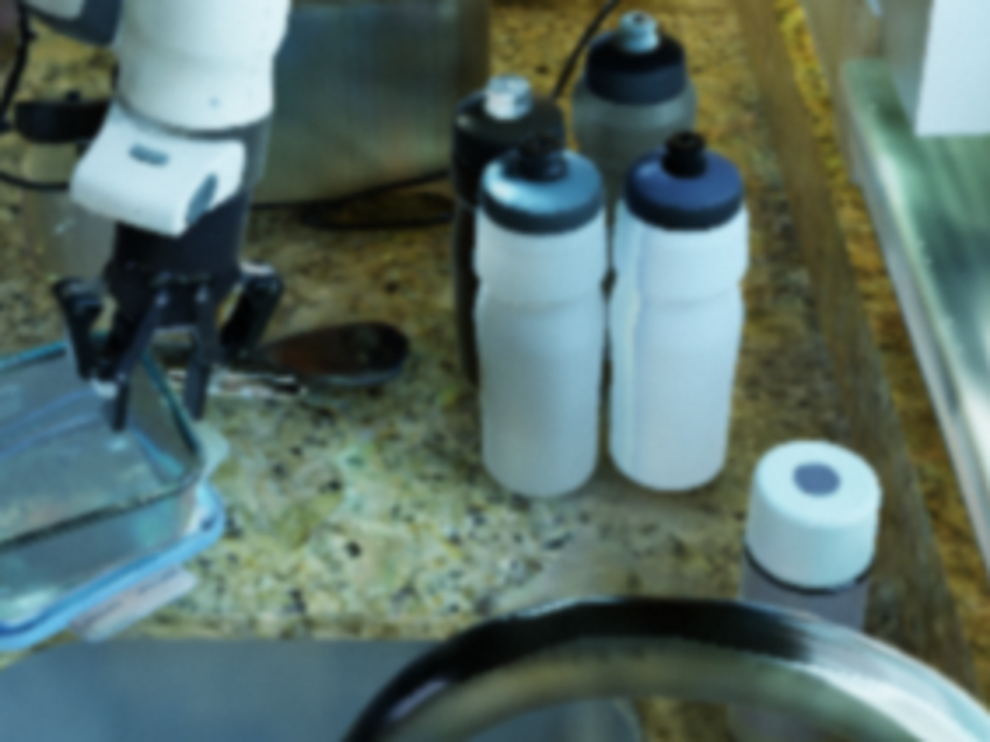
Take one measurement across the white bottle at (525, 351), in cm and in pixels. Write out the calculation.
Actual span ≈ 7.0 cm
Edge pixels: (479, 351), (601, 351)
Span in the image = 601 - 479 = 122 px
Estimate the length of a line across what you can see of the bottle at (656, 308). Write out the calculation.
Actual span ≈ 7.4 cm
Edge pixels: (609, 306), (741, 313)
Span in the image = √((741 - 609)² + (313 - 306)²) = 132 px
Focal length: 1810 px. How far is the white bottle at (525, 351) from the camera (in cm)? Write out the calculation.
Depth = focal length × actual span / span in the image = 1810 × 7.0 / 122 = 103.9 cm
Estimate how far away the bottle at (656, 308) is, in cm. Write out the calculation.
Depth = focal length × actual span / span in the image = 1810 × 7.4 / 132 = 101.5 cm
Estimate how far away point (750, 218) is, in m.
1.32
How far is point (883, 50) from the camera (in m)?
1.10
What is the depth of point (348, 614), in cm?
104.4
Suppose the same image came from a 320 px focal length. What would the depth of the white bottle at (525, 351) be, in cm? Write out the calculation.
Depth = focal length × actual span / span in the image = 320 × 7.0 / 122 = 18.4 cm
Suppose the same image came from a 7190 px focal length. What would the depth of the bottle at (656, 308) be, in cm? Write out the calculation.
Depth = focal length × actual span / span in the image = 7190 × 7.4 / 132 = 403.1 cm
